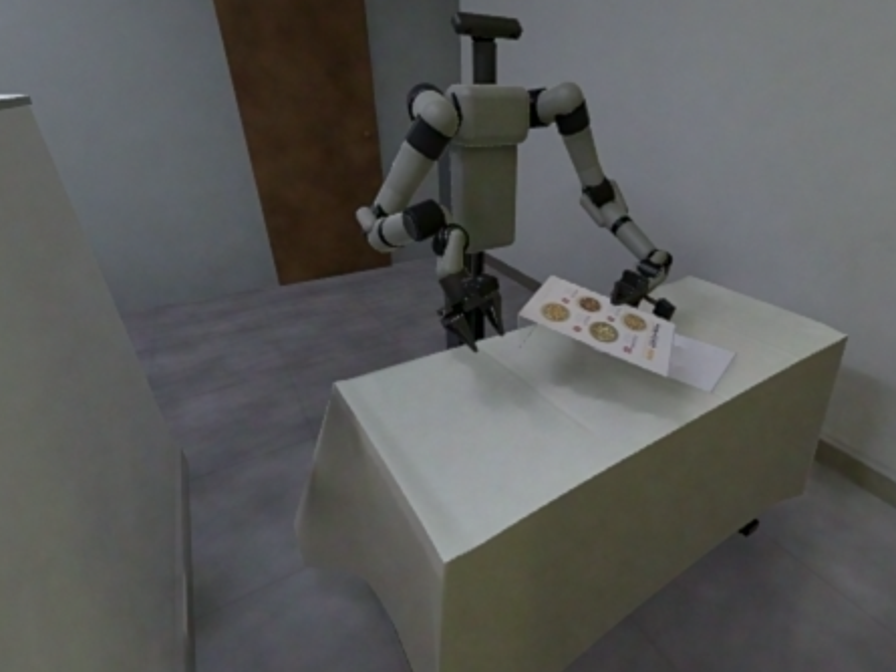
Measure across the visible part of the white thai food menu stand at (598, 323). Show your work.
Physical size ≈ 31.6 cm
Endpoints: (523, 309), (674, 339)
Size in pixels = √((674 − 523)² + (339 − 309)²) = 154 px
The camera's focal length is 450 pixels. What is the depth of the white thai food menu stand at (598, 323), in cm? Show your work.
Distance from the camera = focal length × physical size / size in pixels = 450 × 31.6 / 154 = 92.3 cm
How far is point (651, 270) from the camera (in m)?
1.088
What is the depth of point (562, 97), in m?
1.099
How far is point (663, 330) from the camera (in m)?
0.941
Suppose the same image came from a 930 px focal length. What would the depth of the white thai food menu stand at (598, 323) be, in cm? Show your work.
Distance from the camera = focal length × physical size / size in pixels = 930 × 31.6 / 154 = 190.8 cm
